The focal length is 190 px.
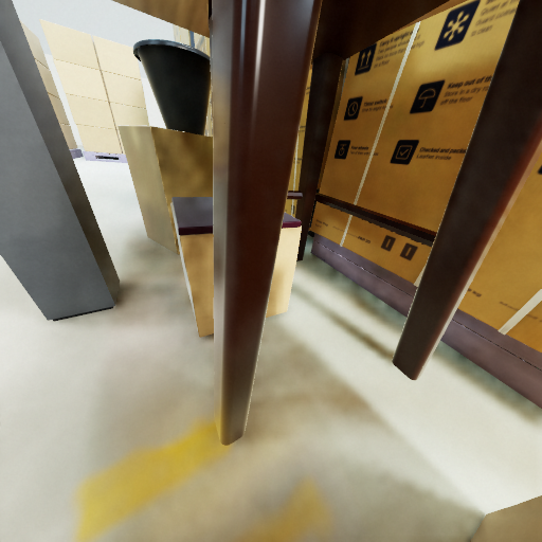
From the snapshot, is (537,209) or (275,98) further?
(537,209)

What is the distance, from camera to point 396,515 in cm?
26.9

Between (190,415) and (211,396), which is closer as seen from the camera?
(190,415)

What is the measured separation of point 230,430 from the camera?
11.57 inches

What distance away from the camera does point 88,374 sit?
1.266 feet

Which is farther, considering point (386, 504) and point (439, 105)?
point (439, 105)

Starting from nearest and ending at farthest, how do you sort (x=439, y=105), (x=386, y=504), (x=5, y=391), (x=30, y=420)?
(x=386, y=504), (x=30, y=420), (x=5, y=391), (x=439, y=105)

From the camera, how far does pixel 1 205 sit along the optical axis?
0.346 m

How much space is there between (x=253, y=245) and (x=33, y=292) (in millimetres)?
594

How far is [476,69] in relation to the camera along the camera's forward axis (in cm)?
39.6

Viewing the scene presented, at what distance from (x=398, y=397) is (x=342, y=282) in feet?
1.431

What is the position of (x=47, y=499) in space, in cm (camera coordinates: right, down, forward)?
(-29.9, 30.4, 25.1)

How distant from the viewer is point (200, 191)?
0.806 m

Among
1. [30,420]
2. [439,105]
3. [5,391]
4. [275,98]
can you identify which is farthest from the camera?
[439,105]

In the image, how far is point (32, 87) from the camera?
1.093ft

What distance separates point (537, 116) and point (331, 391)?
0.503 m

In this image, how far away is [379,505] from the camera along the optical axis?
0.275 meters

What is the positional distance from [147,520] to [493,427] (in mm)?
621

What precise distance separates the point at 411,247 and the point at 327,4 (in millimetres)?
558

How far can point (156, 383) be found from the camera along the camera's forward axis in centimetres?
38.3

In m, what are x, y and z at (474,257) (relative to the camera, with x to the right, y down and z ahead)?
(0.316, -0.021, 0.292)

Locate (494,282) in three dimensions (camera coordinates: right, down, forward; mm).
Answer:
(500, 25, 420)

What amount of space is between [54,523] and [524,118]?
752 mm
